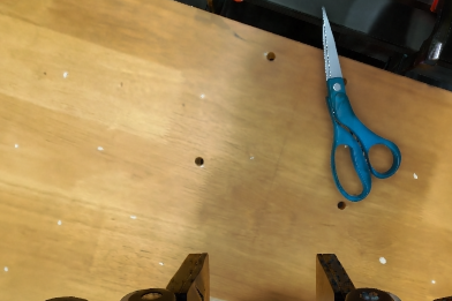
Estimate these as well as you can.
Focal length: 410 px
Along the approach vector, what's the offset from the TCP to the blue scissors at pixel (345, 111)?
approximately 29cm
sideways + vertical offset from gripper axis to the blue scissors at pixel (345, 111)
8cm right, 7cm up
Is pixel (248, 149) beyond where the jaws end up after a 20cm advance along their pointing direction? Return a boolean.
true
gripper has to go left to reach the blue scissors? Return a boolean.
false
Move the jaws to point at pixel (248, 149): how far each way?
2cm left, 3cm up
